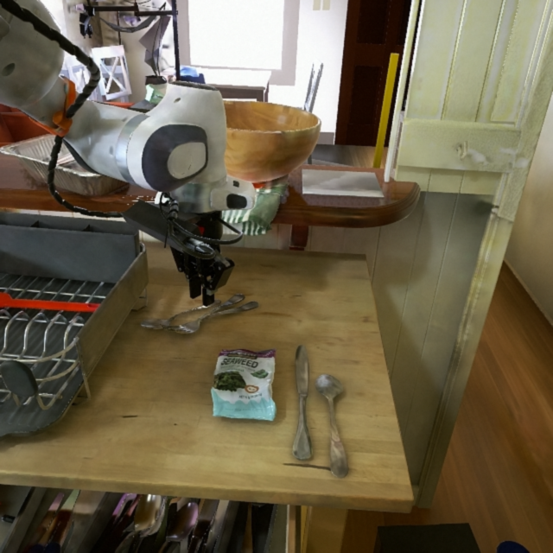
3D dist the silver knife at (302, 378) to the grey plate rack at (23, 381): 0.39 m
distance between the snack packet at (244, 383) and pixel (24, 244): 0.48 m
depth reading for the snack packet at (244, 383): 0.72 m
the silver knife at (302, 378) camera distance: 0.80 m
